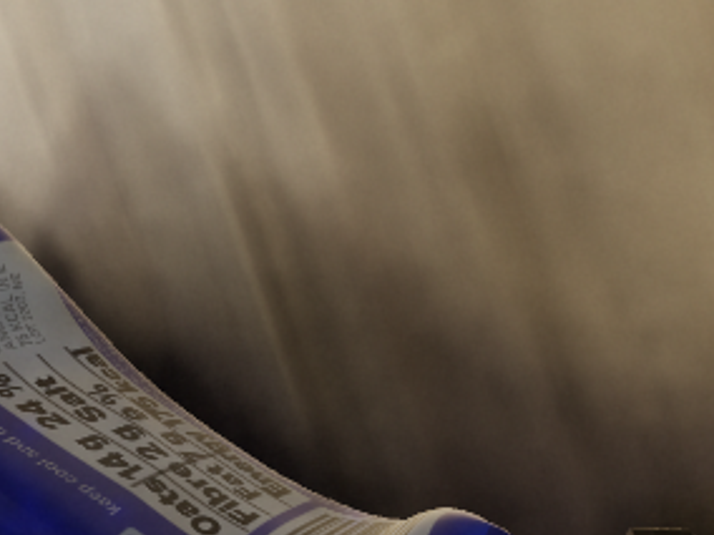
Prompt: What's the range from the camera to the blue packet near <109, 518>?
Response: 17.1 centimetres

Prompt: What's the spatial distance between the spot at <345, 400> and the blue packet near <109, 518>?
Response: 4.0 centimetres

Prompt: From the camera, how far is the spot at <6, 124>?
Response: 22.3 centimetres

